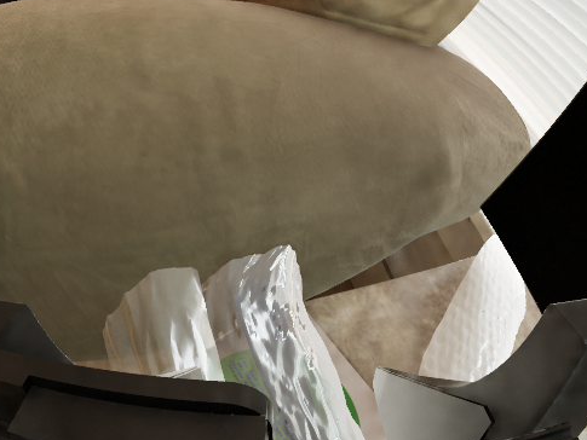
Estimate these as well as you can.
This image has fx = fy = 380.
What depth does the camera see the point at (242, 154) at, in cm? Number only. 18.7
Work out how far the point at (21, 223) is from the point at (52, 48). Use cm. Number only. 9.3
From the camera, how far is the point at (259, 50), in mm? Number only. 211
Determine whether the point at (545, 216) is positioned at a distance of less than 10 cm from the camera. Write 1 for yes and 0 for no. 0
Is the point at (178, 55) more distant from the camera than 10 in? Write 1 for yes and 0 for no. 0
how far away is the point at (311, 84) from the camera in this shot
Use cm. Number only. 21.7
